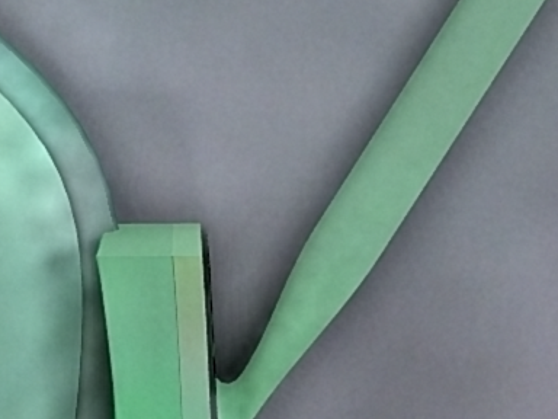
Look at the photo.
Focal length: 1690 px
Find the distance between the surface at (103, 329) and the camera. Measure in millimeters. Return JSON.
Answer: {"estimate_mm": 165}
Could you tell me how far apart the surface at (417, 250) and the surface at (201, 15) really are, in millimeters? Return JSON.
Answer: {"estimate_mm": 32}
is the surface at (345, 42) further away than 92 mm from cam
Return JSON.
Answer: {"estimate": true}
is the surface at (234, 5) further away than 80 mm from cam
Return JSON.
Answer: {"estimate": true}
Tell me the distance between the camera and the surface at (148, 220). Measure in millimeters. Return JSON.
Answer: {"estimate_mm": 171}
